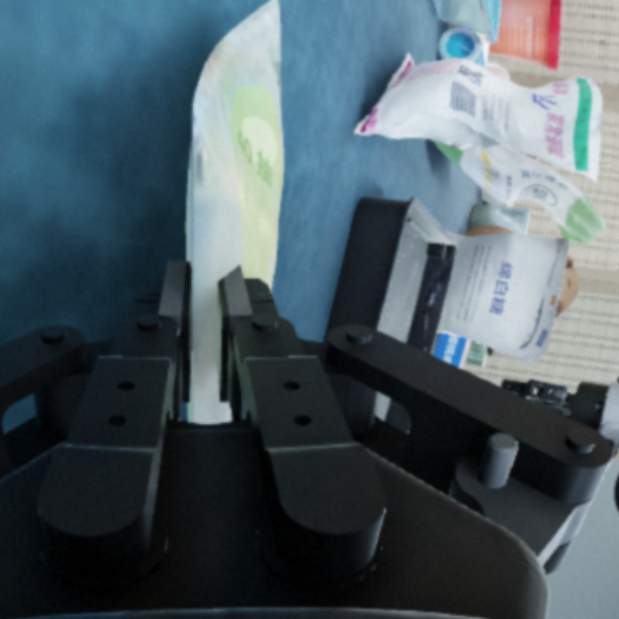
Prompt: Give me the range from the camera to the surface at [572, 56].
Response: approximately 123.5 cm

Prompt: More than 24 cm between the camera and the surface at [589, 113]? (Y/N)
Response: Y

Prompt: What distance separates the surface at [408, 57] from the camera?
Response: approximately 42.2 cm

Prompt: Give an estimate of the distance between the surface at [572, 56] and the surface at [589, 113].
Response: approximately 112.7 cm

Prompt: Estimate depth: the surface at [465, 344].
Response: approximately 92.0 cm

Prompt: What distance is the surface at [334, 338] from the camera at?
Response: approximately 11.5 cm

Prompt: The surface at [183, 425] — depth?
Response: approximately 8.8 cm

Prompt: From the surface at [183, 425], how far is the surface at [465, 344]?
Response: approximately 87.6 cm

